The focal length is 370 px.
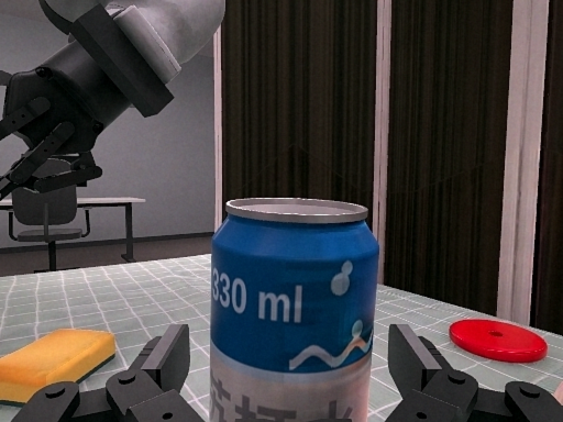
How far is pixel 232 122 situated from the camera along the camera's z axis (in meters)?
1.032

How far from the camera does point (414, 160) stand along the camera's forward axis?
968 millimetres

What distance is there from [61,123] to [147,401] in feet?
1.026

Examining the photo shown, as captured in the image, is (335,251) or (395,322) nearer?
(335,251)

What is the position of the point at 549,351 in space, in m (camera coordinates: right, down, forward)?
(0.298, 0.156, 0.413)

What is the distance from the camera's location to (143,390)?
108 mm

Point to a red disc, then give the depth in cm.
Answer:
[514, 346], 39.6 cm

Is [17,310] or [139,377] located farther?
[17,310]

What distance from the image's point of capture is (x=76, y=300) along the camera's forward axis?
0.589 meters

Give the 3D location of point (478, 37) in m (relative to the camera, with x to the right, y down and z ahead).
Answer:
(0.398, -0.349, 0.750)

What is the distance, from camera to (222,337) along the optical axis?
0.426ft

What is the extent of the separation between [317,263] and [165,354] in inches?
2.51

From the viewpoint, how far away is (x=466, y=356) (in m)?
0.400

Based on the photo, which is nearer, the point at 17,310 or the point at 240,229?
the point at 240,229

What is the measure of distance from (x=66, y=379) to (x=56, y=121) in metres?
0.229

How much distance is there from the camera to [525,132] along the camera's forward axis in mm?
642

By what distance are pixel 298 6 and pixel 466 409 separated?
1.135m

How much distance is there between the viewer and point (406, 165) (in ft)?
3.288
